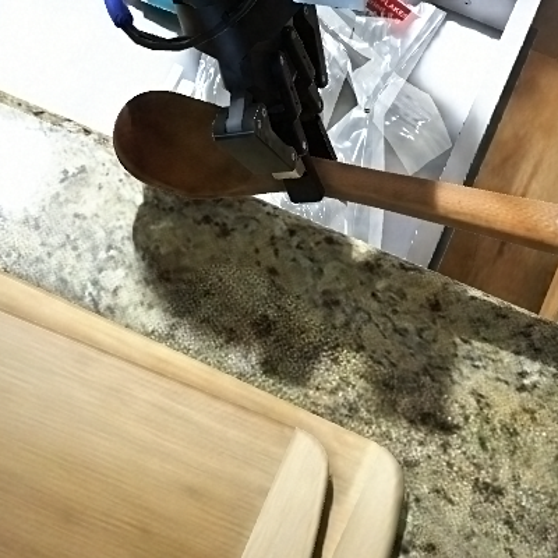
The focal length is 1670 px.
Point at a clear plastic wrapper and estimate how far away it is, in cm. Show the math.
Location: (403, 124)
Endpoints: (394, 97), (434, 157)
Span in pixels = √((434 − 394)² + (157 − 97)²) = 72 px
Physical span ≈ 5.6 cm
Distance from the camera = focal length × physical span ÷ span in pixels = 1670 × 5.6 ÷ 72 = 129.9 cm
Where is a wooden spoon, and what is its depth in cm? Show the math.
Location: (546, 230)
Endpoints: (461, 230), (470, 187)
Span in pixels = √((470 − 461)² + (230 − 187)²) = 44 px
Physical span ≈ 2.7 cm
Distance from the camera = focal length × physical span ÷ span in pixels = 1670 × 2.7 ÷ 44 = 102.5 cm
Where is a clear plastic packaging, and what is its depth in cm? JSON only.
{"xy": [364, 122], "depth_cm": 124.3}
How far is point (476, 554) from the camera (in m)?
1.02
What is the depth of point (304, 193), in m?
1.02
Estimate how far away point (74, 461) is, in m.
0.99
